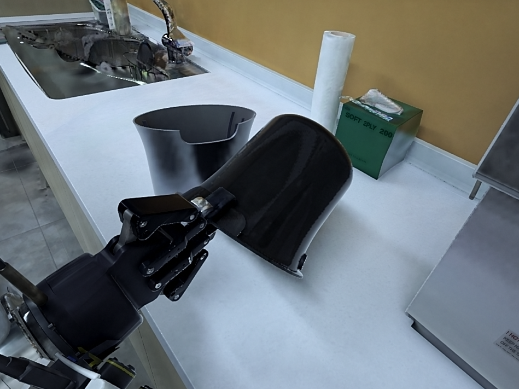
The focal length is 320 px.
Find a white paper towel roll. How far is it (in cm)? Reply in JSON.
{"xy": [324, 108], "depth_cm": 70.3}
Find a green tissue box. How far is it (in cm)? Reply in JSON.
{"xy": [370, 147], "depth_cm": 61.7}
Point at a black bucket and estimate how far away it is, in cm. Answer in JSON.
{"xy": [299, 171], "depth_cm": 33.4}
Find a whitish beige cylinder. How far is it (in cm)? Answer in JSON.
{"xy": [120, 17], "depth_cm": 129.8}
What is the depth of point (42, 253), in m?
1.49
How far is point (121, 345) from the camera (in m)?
1.20
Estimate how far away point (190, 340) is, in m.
0.37
